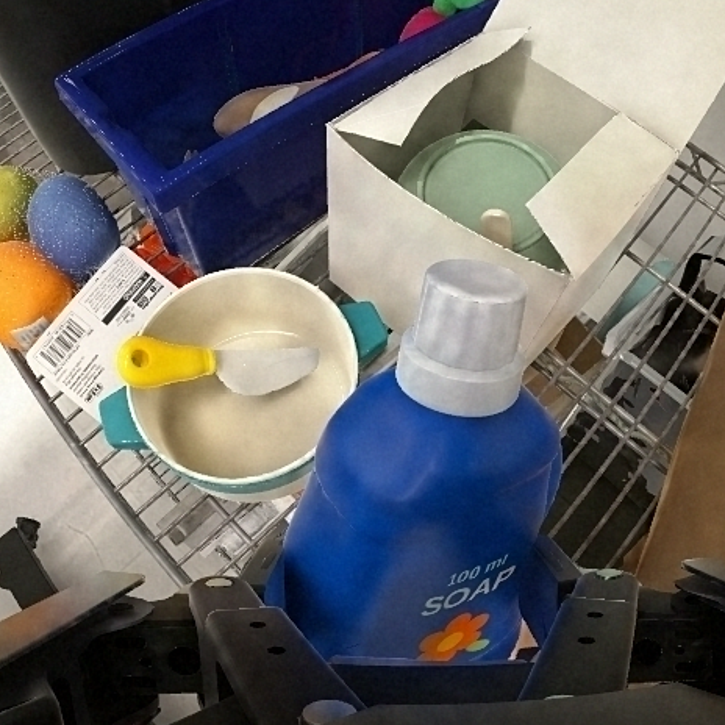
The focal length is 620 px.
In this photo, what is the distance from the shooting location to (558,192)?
0.844 ft

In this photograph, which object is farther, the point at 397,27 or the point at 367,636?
the point at 397,27

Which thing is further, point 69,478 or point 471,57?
point 69,478

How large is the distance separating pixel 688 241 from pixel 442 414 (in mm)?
1361

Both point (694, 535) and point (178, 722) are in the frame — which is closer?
point (178, 722)

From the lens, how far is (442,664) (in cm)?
8.3

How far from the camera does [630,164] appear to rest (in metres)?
0.28

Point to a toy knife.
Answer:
(264, 364)

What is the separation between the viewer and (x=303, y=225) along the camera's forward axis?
0.42 meters

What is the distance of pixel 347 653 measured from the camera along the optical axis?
12.8cm

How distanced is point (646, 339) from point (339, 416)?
1.628 feet

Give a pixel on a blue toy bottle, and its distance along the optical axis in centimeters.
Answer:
[439,580], 12.2 centimeters

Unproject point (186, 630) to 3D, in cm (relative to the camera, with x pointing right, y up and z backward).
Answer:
(-3.2, -4.9, -10.3)

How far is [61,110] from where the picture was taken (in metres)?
0.38

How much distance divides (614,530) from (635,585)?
2.183 feet

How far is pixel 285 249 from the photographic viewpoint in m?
1.00

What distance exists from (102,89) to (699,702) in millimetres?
402

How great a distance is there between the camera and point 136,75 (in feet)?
1.14

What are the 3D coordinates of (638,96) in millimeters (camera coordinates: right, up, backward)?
(153, 145, -298)
